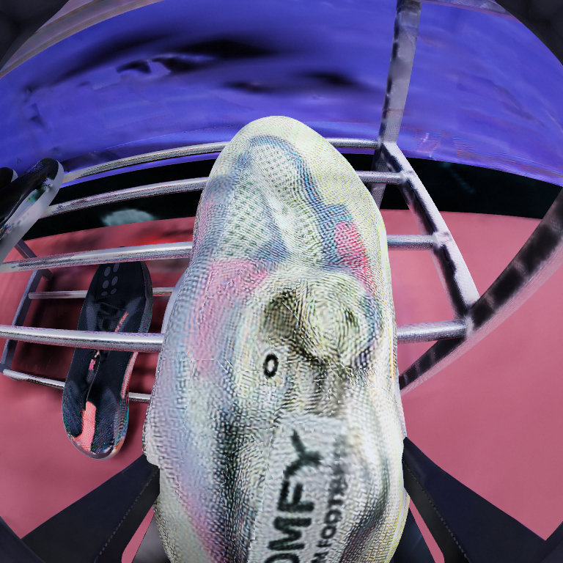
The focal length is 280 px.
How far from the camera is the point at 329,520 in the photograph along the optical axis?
43 millimetres

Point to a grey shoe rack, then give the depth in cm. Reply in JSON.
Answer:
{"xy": [438, 239], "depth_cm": 16.9}

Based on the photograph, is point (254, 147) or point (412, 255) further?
point (412, 255)

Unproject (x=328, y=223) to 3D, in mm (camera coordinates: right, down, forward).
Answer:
(21, -26, 124)

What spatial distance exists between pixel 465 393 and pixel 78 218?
722mm

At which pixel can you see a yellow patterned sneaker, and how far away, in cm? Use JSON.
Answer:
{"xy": [231, 421], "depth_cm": 7.3}

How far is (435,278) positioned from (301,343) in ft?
1.26

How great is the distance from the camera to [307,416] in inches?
2.82

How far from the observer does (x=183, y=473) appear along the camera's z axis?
61mm

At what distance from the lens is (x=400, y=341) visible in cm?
13.9

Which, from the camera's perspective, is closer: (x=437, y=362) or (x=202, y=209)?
(x=202, y=209)

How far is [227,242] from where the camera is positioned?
0.319 feet

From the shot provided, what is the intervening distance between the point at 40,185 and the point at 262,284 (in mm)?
296

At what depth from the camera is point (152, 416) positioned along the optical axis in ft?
0.22

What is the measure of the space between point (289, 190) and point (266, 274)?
7.4 centimetres

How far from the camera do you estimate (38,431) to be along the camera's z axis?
0.859 ft

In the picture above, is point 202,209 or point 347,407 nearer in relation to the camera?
point 347,407

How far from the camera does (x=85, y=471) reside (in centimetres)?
24.1

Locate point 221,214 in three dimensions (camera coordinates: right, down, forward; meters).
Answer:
(-0.024, -0.026, 0.108)
